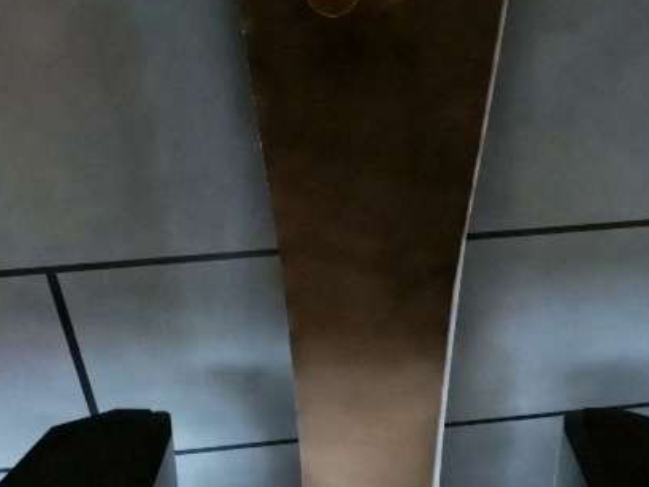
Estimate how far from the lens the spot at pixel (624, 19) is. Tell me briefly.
Approximately 0.089 metres.

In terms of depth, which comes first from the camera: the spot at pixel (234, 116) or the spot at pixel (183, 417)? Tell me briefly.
The spot at pixel (234, 116) is the nearer one.

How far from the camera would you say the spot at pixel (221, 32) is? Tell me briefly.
Its depth is about 0.086 metres.

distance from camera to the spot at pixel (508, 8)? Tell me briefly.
Maybe 0.087 metres.

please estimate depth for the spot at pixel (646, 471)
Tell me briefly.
0.077 metres from the camera.

